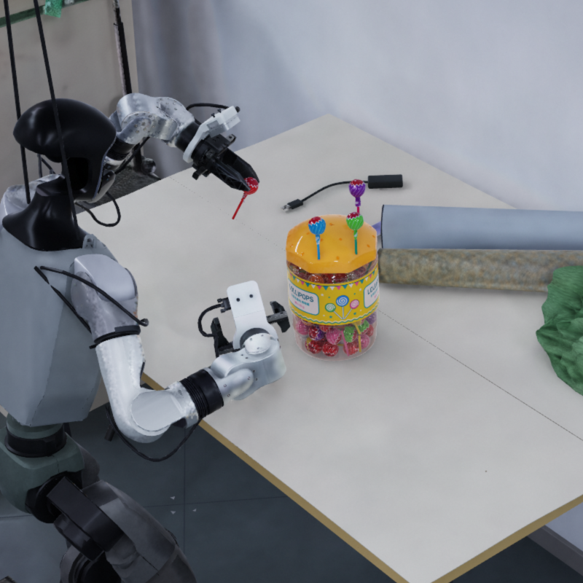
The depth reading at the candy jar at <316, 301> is 2.71 m.
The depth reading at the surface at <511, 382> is 2.71 m.
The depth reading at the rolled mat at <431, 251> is 2.93 m.
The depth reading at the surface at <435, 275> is 2.92 m.
